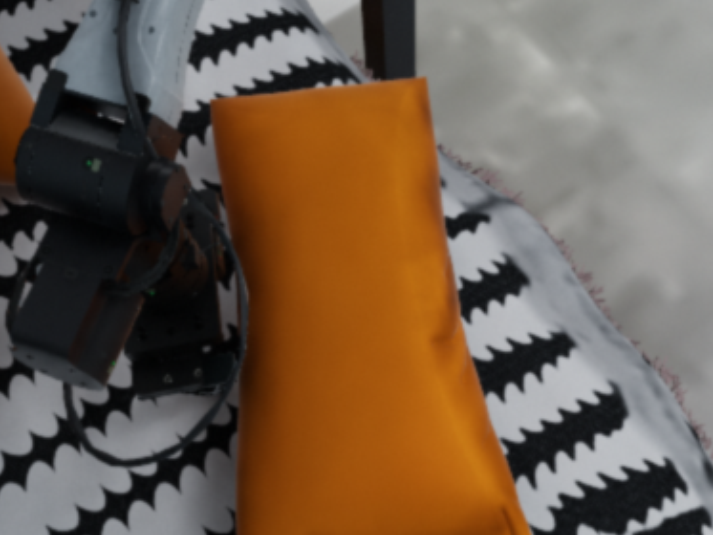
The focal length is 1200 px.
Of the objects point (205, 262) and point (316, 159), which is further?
point (316, 159)

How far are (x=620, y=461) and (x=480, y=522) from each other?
150 mm

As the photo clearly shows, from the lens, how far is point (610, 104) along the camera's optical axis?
4.771 ft

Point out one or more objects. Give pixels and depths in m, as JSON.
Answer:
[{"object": "small oblong orange cushion", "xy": [371, 409], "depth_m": 0.789}]

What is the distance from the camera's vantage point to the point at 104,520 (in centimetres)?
86.5

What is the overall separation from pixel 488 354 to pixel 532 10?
731 mm

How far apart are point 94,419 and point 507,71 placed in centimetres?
78.2

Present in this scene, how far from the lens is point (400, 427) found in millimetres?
786

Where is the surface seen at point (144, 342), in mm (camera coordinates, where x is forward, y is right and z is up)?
(796, -138, -49)

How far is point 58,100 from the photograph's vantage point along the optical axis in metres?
0.651

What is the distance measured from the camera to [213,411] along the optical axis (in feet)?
2.381

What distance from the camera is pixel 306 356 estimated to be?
80.5 centimetres

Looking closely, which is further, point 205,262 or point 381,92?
point 381,92

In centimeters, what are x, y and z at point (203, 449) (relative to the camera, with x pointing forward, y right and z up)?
(88.2, -11.0, -13.2)

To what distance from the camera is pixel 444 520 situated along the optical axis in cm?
78.2

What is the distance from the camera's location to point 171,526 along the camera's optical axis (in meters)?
0.861

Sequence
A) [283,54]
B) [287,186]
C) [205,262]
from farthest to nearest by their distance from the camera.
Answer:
[283,54] > [287,186] > [205,262]

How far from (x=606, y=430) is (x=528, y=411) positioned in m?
0.061
